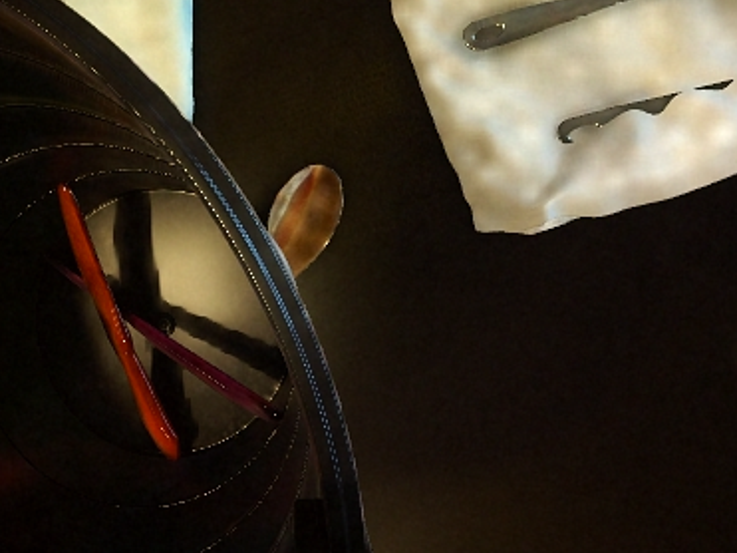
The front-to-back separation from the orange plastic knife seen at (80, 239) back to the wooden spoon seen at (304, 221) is 0.128m.
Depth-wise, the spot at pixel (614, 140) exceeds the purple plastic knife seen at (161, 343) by 0.074m.
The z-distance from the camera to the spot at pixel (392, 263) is 0.492m.
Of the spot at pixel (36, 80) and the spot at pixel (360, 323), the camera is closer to the spot at pixel (36, 80).
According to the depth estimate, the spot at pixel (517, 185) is 0.446m from the camera.
